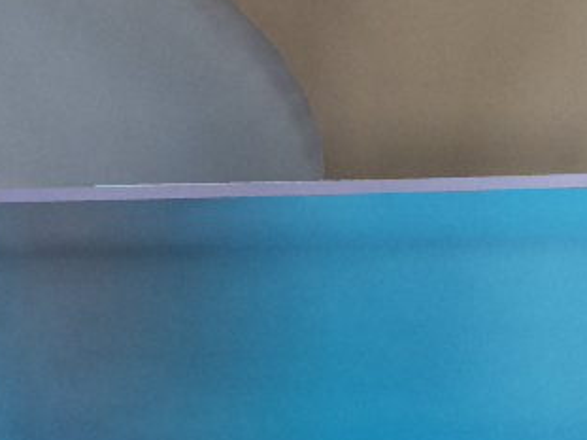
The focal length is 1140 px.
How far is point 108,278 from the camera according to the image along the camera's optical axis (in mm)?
58

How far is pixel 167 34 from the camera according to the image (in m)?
0.083

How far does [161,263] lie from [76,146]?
0.040 metres

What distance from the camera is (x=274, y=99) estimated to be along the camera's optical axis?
8.9 centimetres

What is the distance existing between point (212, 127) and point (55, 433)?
0.124 feet

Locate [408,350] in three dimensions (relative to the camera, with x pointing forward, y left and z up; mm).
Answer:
(58, -6, -7)

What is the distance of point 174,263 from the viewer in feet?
0.189

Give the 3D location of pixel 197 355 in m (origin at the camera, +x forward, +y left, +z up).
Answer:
(0.058, 0.005, -0.007)

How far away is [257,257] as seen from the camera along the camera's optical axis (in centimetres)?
5.7

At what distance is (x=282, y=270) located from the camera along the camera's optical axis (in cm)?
5.7

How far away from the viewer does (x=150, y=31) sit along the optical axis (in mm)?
83

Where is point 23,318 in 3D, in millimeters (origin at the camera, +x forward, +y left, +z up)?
(59, 14, -5)

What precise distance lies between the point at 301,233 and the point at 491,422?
0.014m

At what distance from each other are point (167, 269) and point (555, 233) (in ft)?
0.064

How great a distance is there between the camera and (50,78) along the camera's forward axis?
88 millimetres

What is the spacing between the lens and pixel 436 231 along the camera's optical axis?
5.6 centimetres
